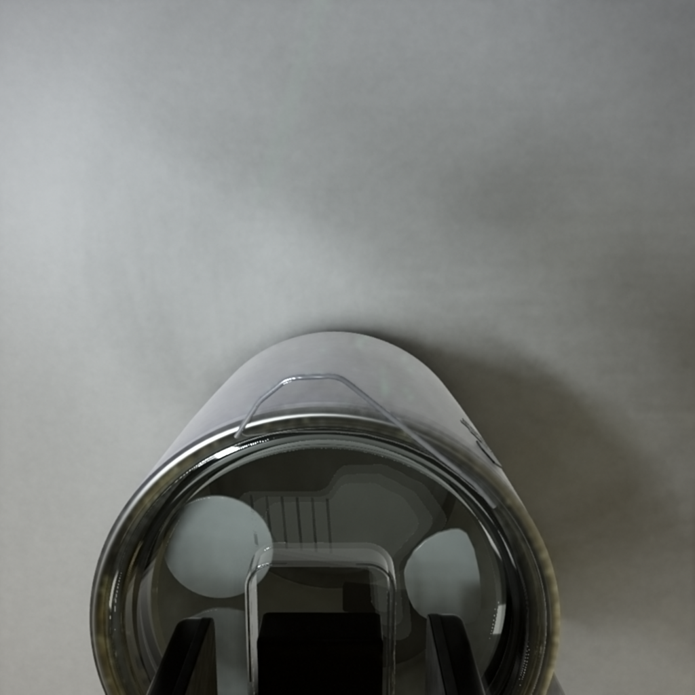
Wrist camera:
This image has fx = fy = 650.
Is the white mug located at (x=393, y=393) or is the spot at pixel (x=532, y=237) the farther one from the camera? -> The spot at pixel (x=532, y=237)
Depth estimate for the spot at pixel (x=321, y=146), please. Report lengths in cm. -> Approximately 19.5 centimeters
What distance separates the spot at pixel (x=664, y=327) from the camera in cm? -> Approximately 20.5 centimeters
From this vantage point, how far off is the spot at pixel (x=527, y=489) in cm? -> Approximately 21.6 centimeters
